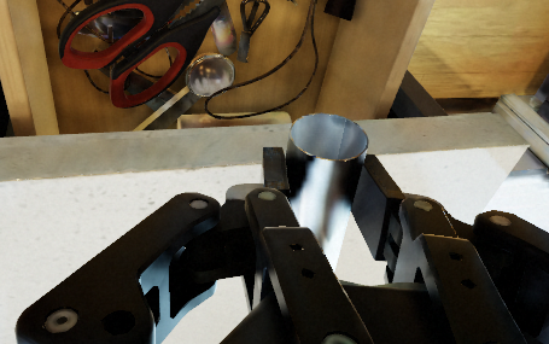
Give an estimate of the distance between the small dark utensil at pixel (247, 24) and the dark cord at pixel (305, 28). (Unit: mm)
47mm

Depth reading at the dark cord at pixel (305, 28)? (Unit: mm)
365mm

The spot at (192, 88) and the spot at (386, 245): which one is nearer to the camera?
The spot at (386, 245)

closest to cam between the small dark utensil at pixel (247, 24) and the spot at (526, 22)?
The small dark utensil at pixel (247, 24)

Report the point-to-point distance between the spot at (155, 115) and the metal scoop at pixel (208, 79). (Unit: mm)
56mm

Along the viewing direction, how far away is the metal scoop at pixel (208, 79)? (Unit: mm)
390mm

